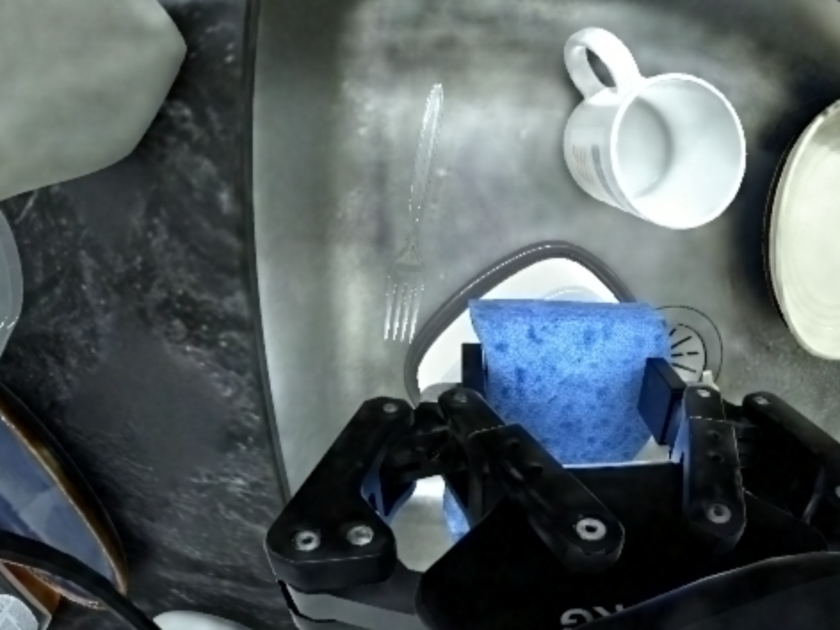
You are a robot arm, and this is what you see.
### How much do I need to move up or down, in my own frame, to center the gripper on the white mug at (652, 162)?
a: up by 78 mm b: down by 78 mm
a: up by 78 mm

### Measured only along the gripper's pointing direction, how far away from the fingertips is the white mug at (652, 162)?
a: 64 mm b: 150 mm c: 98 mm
b: 150 mm

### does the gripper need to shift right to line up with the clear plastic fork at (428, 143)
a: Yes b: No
b: No

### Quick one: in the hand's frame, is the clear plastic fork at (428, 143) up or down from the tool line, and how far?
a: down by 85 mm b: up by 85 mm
b: up by 85 mm

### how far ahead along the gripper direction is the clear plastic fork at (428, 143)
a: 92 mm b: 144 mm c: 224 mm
b: 144 mm

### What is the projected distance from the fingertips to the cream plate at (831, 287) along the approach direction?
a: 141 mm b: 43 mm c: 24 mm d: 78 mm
a: 141 mm

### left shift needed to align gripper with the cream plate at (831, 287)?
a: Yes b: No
b: No

